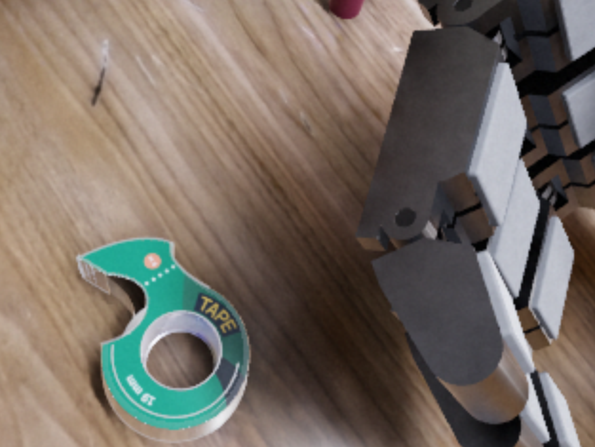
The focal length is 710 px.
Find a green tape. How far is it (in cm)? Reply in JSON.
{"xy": [158, 413], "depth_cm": 24.8}
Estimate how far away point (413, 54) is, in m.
0.18
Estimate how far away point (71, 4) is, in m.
0.35
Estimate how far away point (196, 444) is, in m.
0.27
